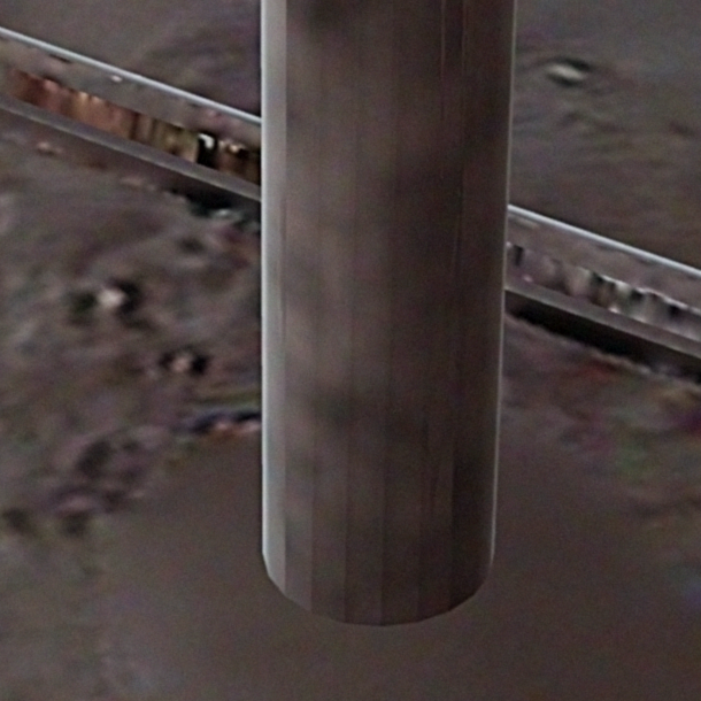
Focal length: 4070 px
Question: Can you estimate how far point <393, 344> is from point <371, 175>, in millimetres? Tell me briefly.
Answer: The 3D distance between point <371, 175> and point <393, 344> comes to 46 mm.

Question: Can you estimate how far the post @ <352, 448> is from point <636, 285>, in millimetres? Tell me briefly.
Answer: The 3D distance between point <636, 285> and the post @ <352, 448> comes to 137 mm.

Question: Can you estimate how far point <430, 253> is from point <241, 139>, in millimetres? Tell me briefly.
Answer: The 3D distance between point <241, 139> and point <430, 253> comes to 204 mm.

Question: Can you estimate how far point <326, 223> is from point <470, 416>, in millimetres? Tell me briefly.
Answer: The 3D distance between point <470, 416> and point <326, 223> comes to 66 mm.

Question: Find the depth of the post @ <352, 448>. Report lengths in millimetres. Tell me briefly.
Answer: The post @ <352, 448> appears at a camera distance of 917 mm.

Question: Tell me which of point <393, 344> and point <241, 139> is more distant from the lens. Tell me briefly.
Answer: Of point <393, 344> and point <241, 139>, the one with the larger depth is point <241, 139>.

